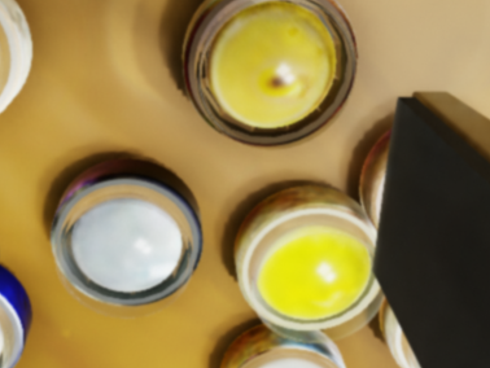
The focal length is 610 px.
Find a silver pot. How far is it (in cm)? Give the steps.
Location: (95, 259)
Opposite edges: (61, 230), (191, 273)
Size in the image = sqrt((191 - 61)^2 + (273 - 230)^2) = 137 px
Actual size ≈ 3.3 cm
Distance = focal length * actual size / size in the image = 610 * 3.3 / 137 = 14.7 cm
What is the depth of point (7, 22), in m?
0.13
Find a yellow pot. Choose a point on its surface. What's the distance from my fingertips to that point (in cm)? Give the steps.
Where the fingertips would meet: at (183, 183), depth ≈ 7.8 cm
Yellow pot: at (291, 69), depth ≈ 12.9 cm
Forward = object depth - fingertip depth = 12.9 - 7.8 = 5.1 cm
Right of the fingertips ≈ 2.4 cm
Down from the fingertips ≈ -2.1 cm
Straight-line distance = sqrt(forward^2 + right^2 + down^2) = sqrt(5.1^2 + 2.4^2 + (-2.1)^2) = 6.0 cm
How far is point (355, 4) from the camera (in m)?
0.14
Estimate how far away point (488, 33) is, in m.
0.14
